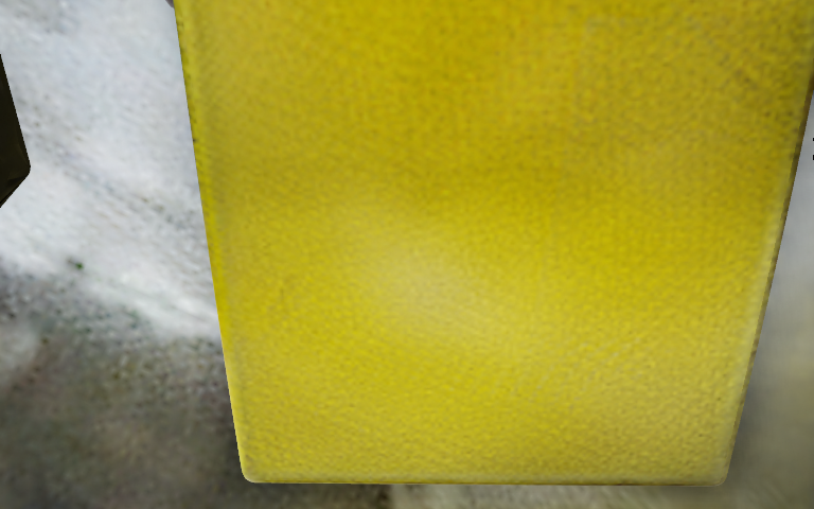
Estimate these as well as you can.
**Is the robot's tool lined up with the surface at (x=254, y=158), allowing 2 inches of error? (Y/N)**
Y

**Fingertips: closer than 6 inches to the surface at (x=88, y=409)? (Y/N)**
Y

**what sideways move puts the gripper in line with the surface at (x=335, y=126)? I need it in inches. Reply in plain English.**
About 0.4 inches left.

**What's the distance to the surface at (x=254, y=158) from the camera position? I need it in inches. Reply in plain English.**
Roughly 4.0 inches.

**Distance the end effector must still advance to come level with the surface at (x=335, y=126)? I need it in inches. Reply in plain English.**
0.2 inches more.

